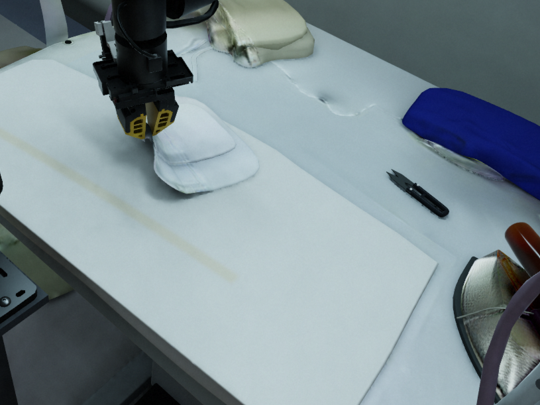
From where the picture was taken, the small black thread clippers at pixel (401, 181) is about 86.1 centimeters away.
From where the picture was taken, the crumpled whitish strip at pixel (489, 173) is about 90.7 centimeters away.
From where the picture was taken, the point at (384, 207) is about 82.6 centimeters away.
